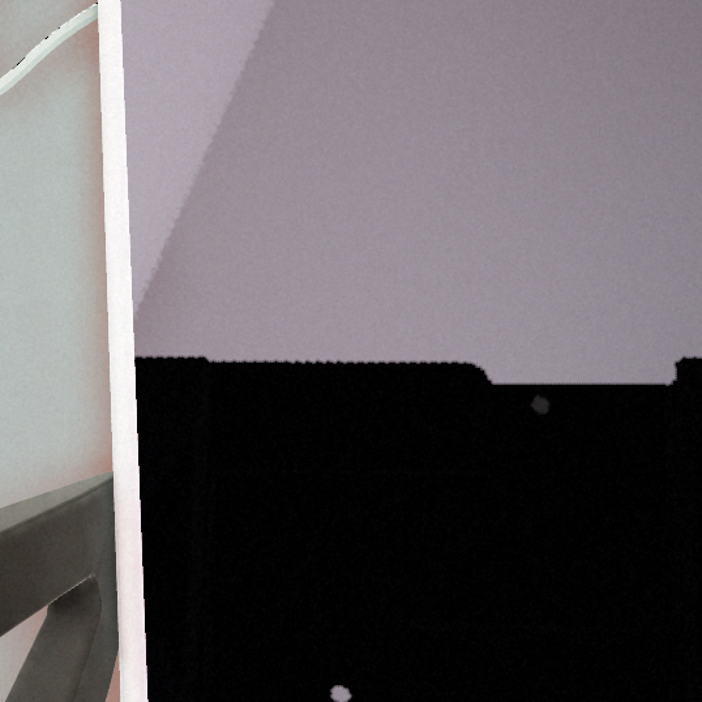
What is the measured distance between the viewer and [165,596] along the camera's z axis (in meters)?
0.130

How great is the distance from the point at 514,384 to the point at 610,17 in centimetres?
4.3

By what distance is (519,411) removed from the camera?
0.404 ft

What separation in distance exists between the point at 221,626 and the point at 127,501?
0.019 m

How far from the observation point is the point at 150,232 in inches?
4.89

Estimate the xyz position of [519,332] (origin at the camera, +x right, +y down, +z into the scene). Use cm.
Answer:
(2.0, -0.2, 12.2)

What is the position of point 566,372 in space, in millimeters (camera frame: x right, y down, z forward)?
(25, 2, 122)

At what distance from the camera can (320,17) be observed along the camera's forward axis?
119 mm

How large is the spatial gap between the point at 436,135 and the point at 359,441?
0.037m

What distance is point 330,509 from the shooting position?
127 millimetres

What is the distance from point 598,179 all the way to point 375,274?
28 mm

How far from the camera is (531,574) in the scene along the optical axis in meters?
0.126

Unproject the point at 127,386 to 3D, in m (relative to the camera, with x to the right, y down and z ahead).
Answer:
(-0.026, 0.004, 0.127)

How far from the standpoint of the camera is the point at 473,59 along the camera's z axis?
118mm

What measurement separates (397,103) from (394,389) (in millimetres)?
33

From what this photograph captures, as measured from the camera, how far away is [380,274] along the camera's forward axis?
122 millimetres

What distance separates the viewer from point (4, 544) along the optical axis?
10.1 cm
